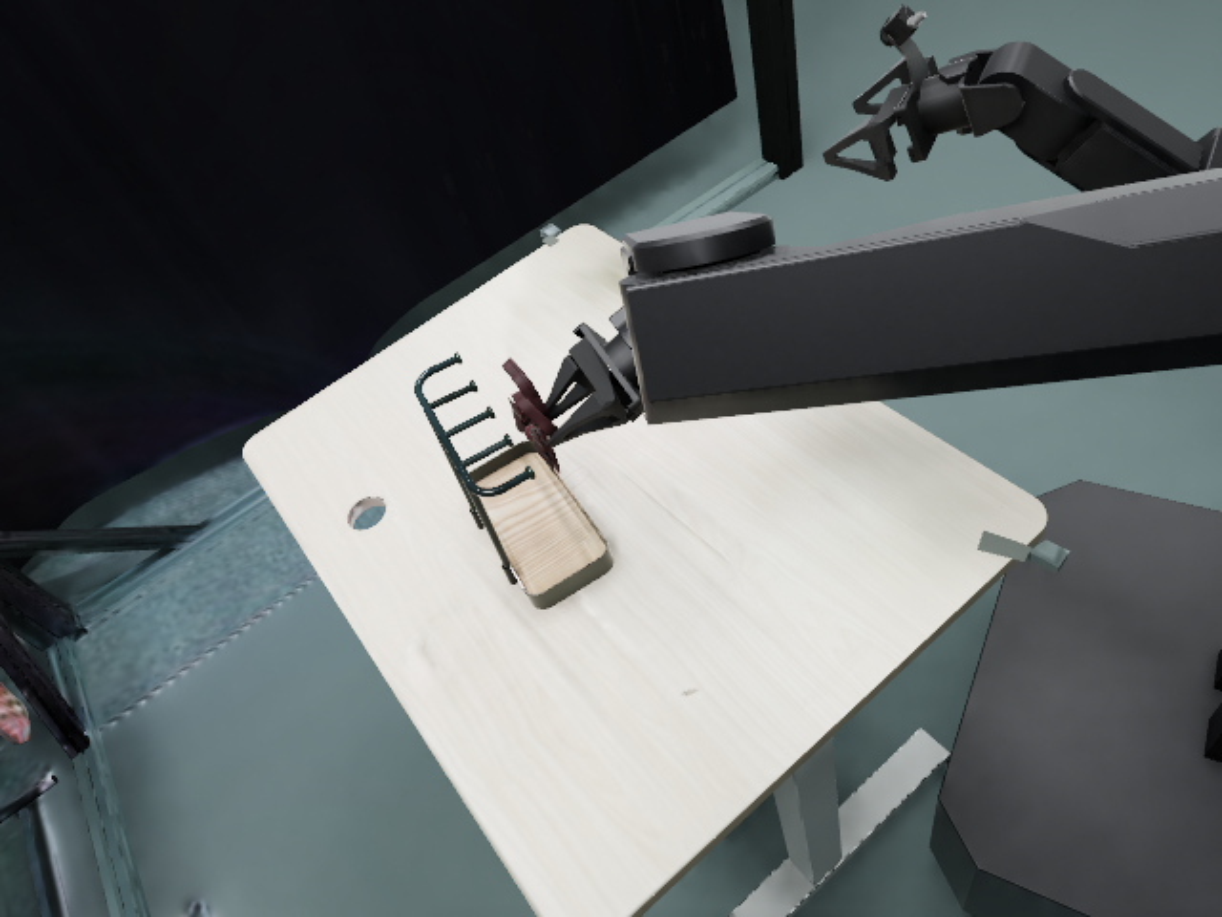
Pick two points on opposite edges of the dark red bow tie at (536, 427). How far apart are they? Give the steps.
True size ≈ 12.5 cm
Edges: (504, 362), (559, 472)
Size in pixels = √((559 − 504)² + (472 − 362)²) = 123 px
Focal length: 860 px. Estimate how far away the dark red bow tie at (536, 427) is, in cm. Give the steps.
Distance = focal length × true size ÷ size in pixels = 860 × 12.5 ÷ 123 = 87.4 cm
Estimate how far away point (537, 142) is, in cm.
207.6
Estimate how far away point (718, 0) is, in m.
2.193
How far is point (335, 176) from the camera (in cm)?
183.7
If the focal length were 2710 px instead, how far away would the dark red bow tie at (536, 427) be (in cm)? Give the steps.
Distance = focal length × true size ÷ size in pixels = 2710 × 12.5 ÷ 123 = 275.4 cm
